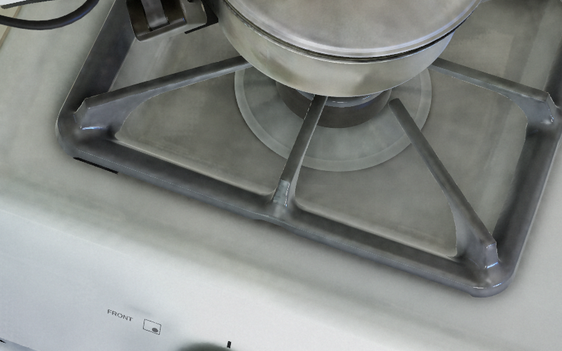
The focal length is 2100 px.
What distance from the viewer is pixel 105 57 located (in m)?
1.18

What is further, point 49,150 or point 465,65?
point 465,65

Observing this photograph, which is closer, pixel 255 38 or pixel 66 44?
pixel 255 38

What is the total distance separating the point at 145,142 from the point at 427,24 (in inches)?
7.93

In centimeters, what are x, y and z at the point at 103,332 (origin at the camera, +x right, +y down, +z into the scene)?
(-10.0, 8.8, 117.7)

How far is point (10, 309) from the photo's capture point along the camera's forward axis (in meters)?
1.19

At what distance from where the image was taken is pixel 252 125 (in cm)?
120.5

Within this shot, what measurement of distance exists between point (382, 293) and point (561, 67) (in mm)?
180

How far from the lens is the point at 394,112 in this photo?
45.38 inches

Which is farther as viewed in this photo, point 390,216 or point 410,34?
point 390,216

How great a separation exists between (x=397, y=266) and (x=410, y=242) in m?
0.04

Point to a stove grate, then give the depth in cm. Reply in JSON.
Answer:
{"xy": [89, 119], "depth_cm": 114.5}

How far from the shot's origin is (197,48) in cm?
122.9

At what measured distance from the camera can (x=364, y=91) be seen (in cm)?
111.8

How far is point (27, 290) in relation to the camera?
1.17m

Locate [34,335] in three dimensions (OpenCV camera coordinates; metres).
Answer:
(-0.141, 0.092, 1.203)

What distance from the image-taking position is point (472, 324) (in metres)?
1.12

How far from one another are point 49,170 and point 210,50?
0.448 feet
